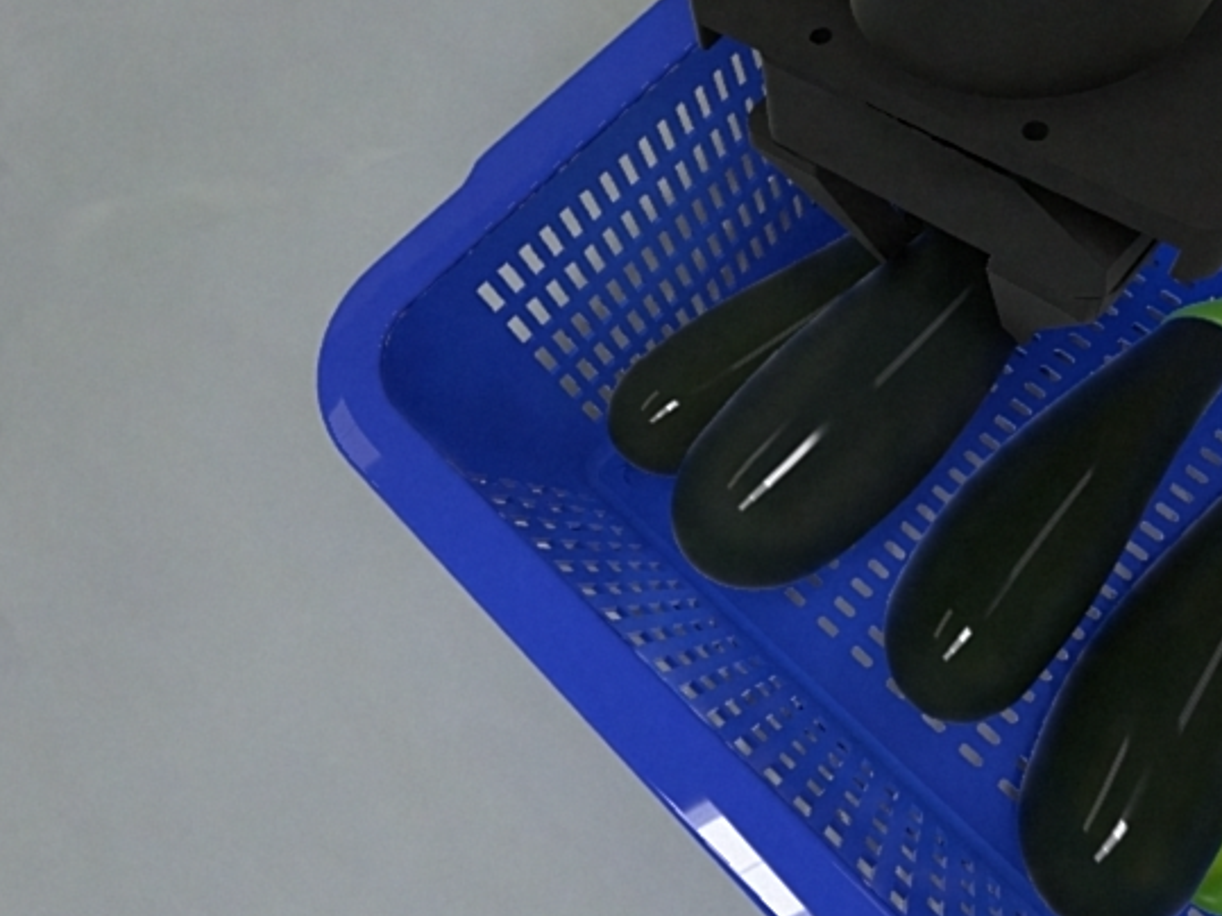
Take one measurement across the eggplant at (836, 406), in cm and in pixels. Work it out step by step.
Real size ≈ 4.4 cm
Endpoints: (779, 349), (918, 487)
Size in the image = √((918 − 779)² + (487 − 349)²) = 196 px
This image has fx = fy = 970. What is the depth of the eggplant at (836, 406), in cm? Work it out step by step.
Distance = focal length × real size ÷ size in the image = 970 × 4.4 ÷ 196 = 21.8 cm
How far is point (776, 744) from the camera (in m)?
0.21
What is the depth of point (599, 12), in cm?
41.5
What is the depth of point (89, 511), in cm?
34.8
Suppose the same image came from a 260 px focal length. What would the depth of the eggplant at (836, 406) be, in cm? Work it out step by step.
Distance = focal length × real size ÷ size in the image = 260 × 4.4 ÷ 196 = 5.8 cm
